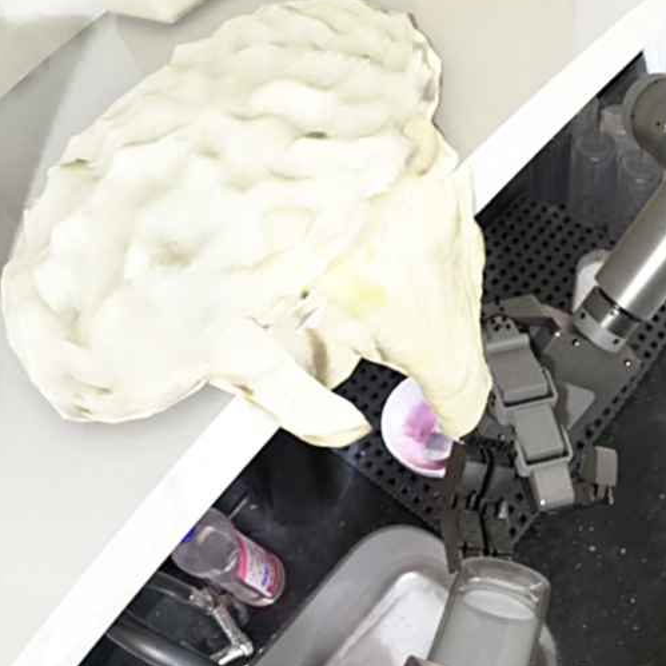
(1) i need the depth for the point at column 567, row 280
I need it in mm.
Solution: 799
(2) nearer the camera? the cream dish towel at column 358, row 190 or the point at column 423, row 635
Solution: cream dish towel at column 358, row 190
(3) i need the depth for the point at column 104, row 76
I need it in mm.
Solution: 328
